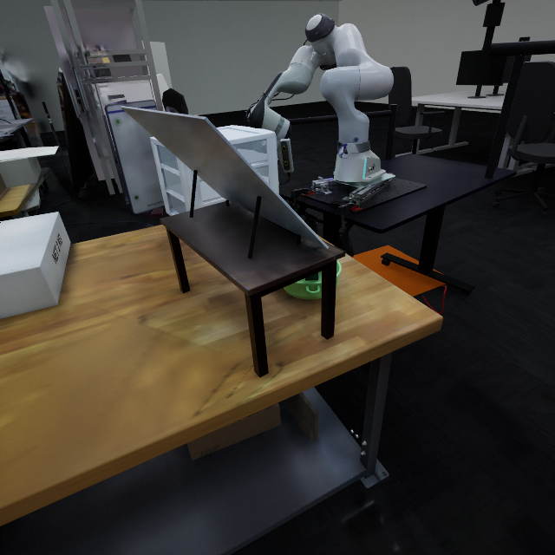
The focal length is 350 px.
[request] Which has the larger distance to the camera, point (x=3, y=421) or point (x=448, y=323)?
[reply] Point (x=448, y=323)
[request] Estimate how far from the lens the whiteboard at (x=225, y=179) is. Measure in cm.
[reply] 65.8 cm
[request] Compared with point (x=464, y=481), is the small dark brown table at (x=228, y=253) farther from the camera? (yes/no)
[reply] No
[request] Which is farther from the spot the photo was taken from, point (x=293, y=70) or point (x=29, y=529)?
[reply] Point (x=293, y=70)
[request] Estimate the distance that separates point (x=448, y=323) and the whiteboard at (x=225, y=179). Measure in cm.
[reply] 159.2 cm
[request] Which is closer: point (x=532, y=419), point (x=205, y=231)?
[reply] Point (x=205, y=231)
